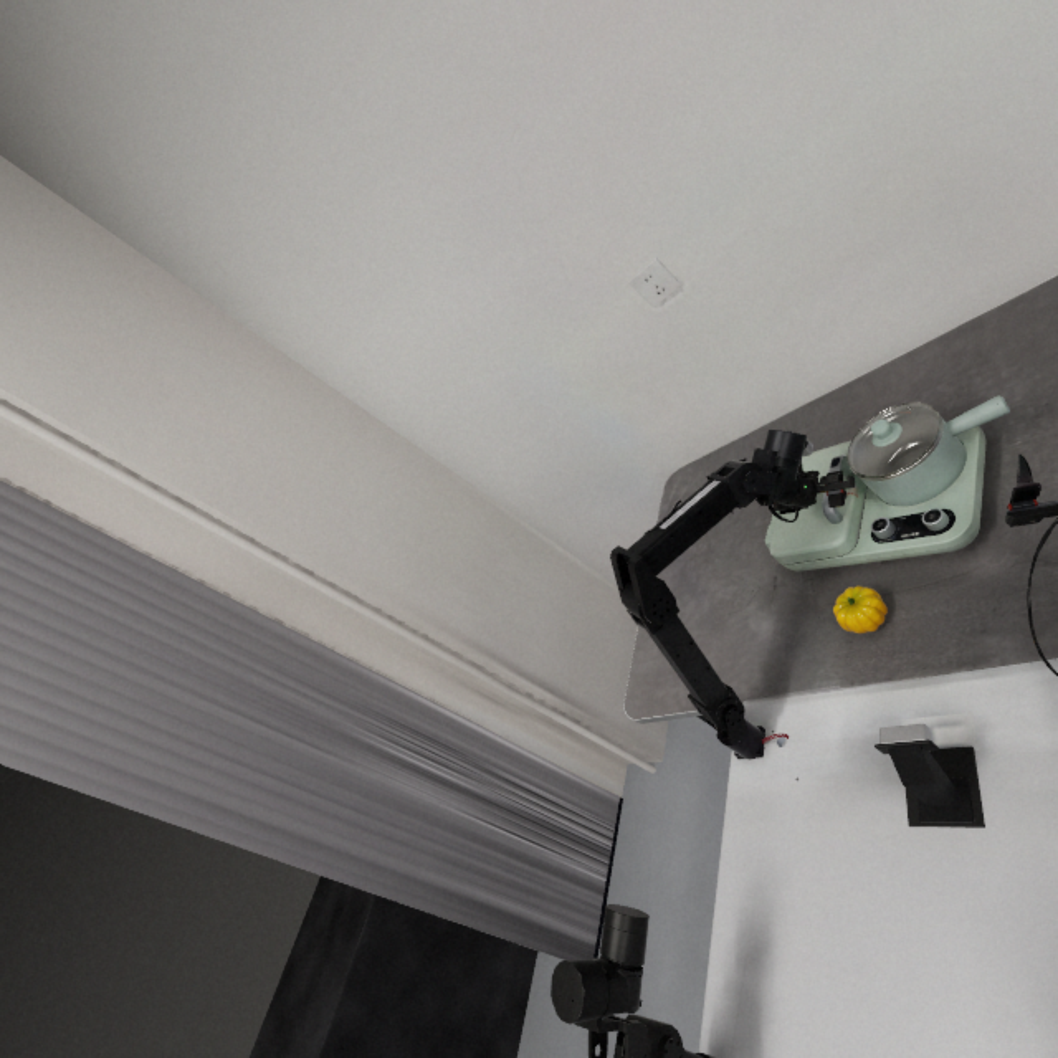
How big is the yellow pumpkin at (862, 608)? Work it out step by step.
Physical size ≈ 8.1 cm
Edge pixels: (843, 628), (877, 593)
Apparent size = √((877 − 843)² + (628 − 593)²) = 49 px
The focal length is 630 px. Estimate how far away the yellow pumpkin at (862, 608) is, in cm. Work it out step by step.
Depth = focal length × physical size ÷ apparent size = 630 × 8.1 ÷ 49 = 104.1 cm
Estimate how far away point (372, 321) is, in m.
1.700
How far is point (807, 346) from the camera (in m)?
1.433
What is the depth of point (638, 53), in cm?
107.7
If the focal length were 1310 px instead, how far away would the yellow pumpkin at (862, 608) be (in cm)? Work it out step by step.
Depth = focal length × physical size ÷ apparent size = 1310 × 8.1 ÷ 49 = 216.6 cm
